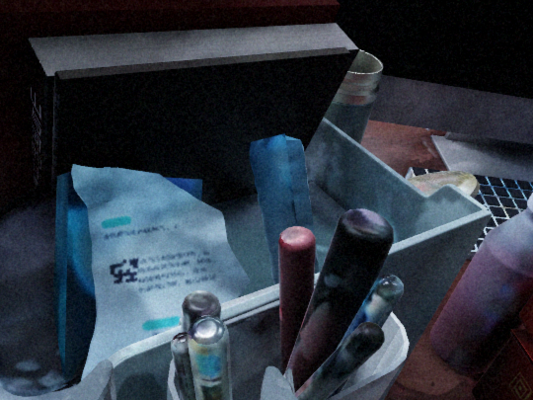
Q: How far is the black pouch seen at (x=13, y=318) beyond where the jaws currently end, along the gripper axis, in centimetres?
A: 9.9 centimetres from the fingertips.
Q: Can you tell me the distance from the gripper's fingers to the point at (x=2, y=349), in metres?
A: Looks like 0.142 metres.
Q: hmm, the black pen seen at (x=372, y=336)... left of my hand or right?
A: Looks like right.
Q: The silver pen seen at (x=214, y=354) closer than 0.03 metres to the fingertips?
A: Yes
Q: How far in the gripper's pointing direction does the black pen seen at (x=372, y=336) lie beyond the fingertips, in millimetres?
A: Approximately 32 millimetres.
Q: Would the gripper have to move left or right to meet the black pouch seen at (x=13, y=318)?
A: I'd say left.
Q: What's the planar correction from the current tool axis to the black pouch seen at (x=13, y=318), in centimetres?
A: Move the gripper 8.7 centimetres left and 6.0 centimetres down.
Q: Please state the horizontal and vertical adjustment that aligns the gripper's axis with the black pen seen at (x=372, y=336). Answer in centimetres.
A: Go 4.3 centimetres right and 1.2 centimetres down.
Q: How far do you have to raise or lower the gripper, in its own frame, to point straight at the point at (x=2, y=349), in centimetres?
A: The up/down move of the end effector in its own frame that lines it up with the point at (x=2, y=349) is 6.7 centimetres down.
